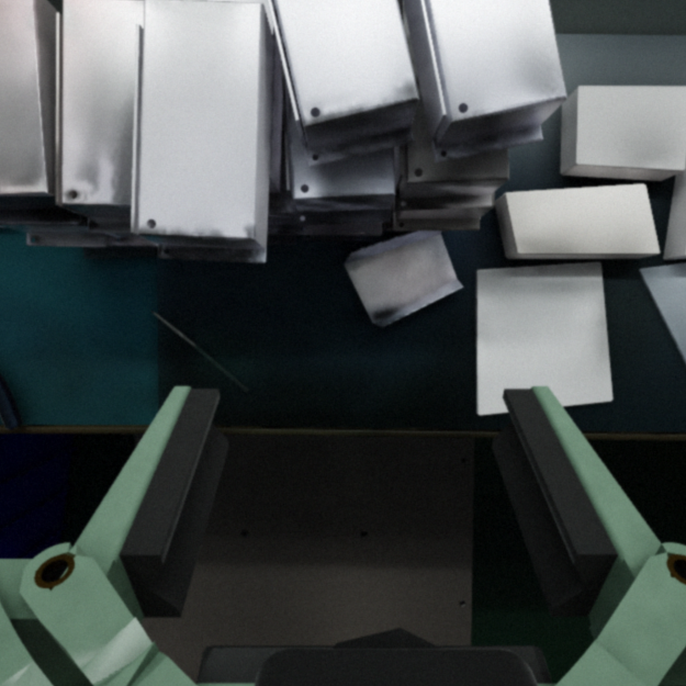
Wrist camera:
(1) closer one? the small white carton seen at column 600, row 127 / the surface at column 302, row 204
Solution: The surface at column 302, row 204.
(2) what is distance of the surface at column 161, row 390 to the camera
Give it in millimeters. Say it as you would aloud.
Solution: Three hundred seventy-four millimetres.
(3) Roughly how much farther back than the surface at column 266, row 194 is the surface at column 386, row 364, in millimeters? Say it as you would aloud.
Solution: One hundred thirty-eight millimetres.
